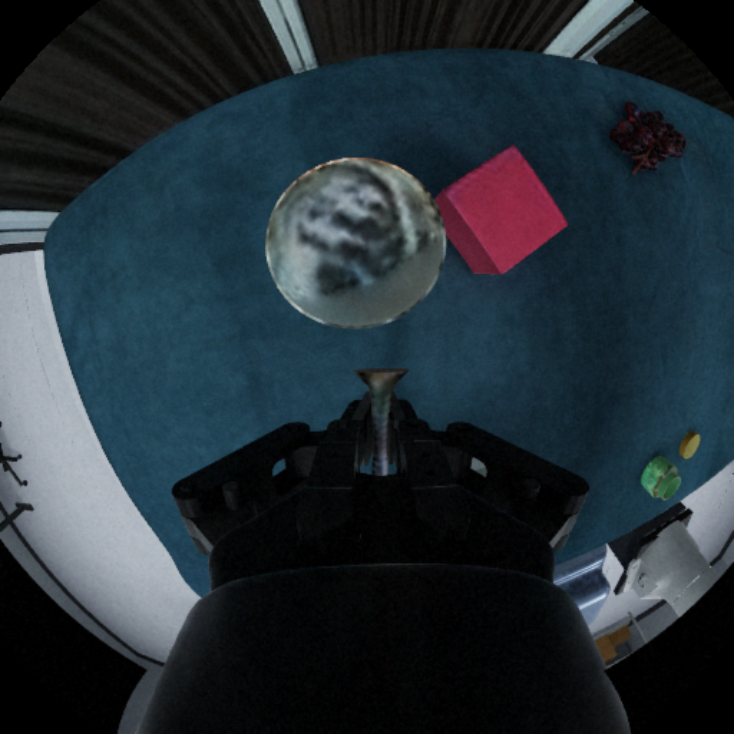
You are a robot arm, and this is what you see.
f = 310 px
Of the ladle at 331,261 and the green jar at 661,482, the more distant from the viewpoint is the green jar.
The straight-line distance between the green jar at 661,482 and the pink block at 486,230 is 445 millimeters.
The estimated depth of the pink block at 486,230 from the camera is 186 millimeters.
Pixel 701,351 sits 270 millimeters from the camera.
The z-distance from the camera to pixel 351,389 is 299 millimeters.
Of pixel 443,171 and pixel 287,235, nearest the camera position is pixel 287,235.
